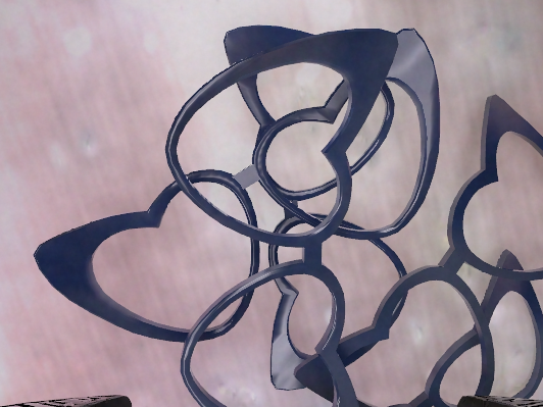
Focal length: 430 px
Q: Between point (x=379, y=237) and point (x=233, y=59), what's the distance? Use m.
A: 0.083 m
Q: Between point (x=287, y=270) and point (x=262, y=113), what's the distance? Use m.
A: 0.062 m
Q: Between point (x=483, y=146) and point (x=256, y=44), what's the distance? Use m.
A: 0.091 m
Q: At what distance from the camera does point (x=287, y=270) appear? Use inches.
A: 5.6 in
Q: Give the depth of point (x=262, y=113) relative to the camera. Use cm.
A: 16.5 cm
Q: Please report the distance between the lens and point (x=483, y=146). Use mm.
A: 159 mm
